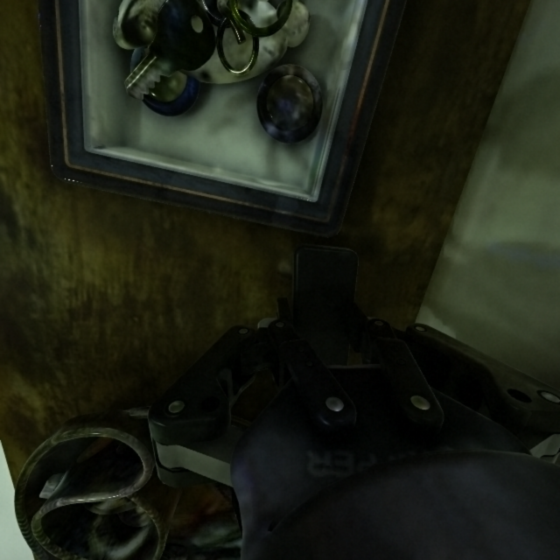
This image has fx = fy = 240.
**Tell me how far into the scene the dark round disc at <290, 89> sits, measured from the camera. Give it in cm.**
13

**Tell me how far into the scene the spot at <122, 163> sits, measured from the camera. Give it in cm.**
13

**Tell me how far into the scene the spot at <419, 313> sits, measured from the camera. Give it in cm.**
19

